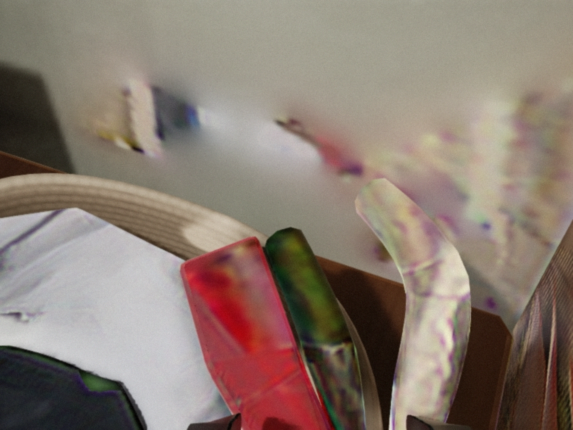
In the wrist view, the vertical jog that puts the tool tip in line with point (84, 367) is 1.0 centimetres up.
To be in line with point (84, 367), the fingertips should slide 10.0 centimetres to the left.
Measured from the fingertips in the gripper frame, point (80, 369) lies 10.1 centimetres to the left, 1.0 centimetres up and 4.0 centimetres forward.
The forward distance from the fingertips along the gripper's pointing direction to point (411, 400) is 1.1 centimetres.
Going by the hand-eye camera, the hand must shift toward the red elongated slab up.
